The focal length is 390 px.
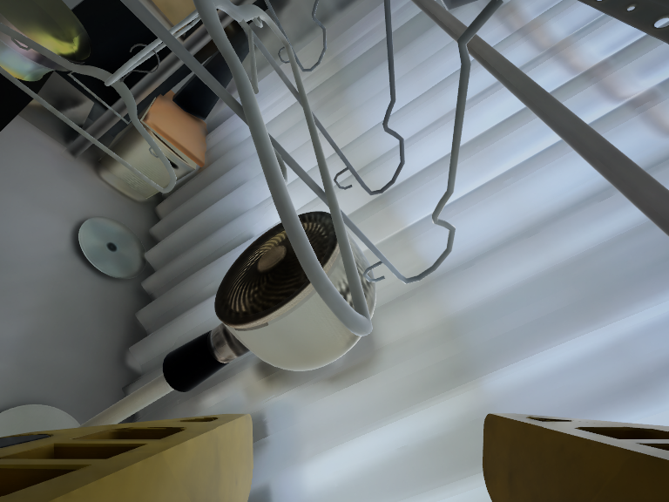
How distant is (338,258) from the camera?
0.793 m

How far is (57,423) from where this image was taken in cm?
108.9

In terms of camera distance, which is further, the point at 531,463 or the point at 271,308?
the point at 271,308

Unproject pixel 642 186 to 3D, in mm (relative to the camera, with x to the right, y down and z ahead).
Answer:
(248, -52, 312)

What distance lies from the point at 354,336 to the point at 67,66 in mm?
647

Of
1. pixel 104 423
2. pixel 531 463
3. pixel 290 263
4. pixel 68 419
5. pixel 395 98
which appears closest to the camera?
pixel 531 463

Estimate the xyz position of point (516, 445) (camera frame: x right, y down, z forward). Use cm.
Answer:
(3.1, 3.3, 6.5)

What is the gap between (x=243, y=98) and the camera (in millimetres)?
210

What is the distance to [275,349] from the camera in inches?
23.16

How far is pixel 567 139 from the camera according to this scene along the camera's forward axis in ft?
1.244

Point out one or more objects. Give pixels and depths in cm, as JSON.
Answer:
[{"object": "round flat disc", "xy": [104, 240], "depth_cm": 157.2}, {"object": "orange-brown lid", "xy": [164, 125], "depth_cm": 175.9}, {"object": "grey wire hanger", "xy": [392, 93], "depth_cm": 39.7}, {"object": "white plastic hanger", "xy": [361, 320], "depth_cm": 18.3}]

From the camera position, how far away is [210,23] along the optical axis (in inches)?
8.75

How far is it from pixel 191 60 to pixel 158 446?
0.625 ft

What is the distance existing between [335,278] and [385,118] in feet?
0.812

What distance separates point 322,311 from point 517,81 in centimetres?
38.3

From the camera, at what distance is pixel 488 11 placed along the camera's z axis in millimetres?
201

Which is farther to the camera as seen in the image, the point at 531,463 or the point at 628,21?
the point at 628,21

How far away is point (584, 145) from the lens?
0.361 meters
